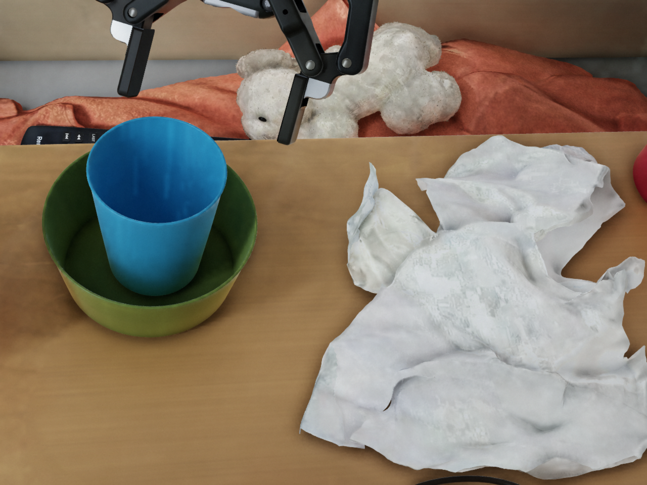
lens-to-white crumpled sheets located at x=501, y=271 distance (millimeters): 690
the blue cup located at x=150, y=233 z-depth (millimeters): 631
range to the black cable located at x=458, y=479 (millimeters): 649
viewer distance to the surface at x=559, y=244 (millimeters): 751
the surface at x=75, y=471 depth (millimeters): 632
